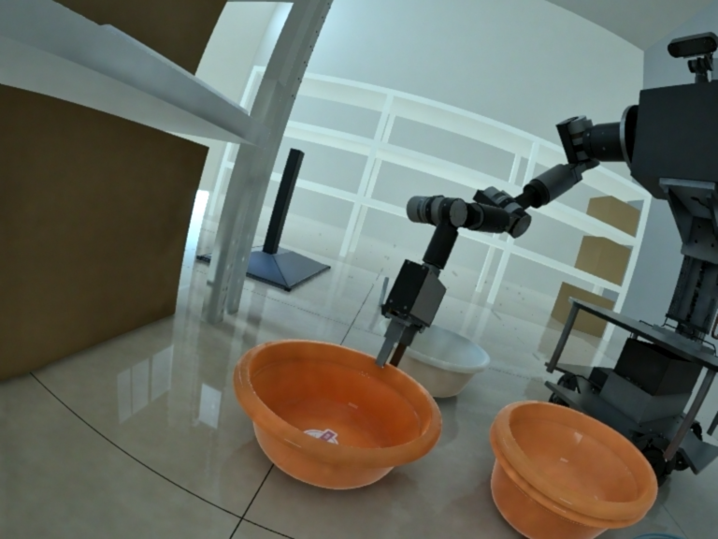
distance from the dark stand at [268, 260] to the point at [329, 335] is roughly 595 mm
From the viewpoint of this photo, the dark stand at [268, 260] is 1419 mm away.
When the point at [162, 327] and the point at [336, 423] are compared by distance to the camera, the closer is the point at [336, 423].
